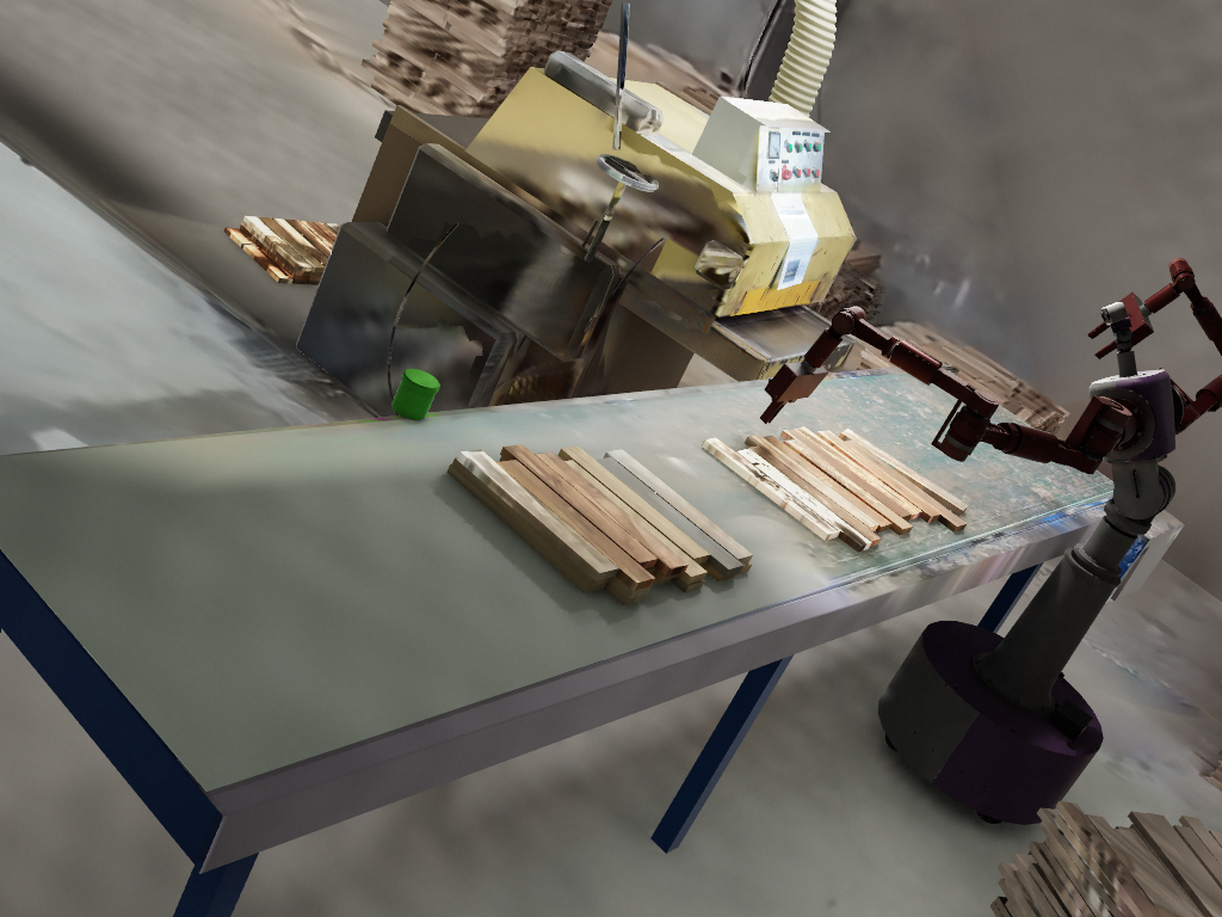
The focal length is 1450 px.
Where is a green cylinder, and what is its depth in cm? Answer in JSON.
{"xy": [407, 397], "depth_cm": 273.5}
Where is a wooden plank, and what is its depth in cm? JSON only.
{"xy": [554, 525], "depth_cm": 252.3}
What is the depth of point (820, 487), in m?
3.316
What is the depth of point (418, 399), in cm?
273.5
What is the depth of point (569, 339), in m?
4.220
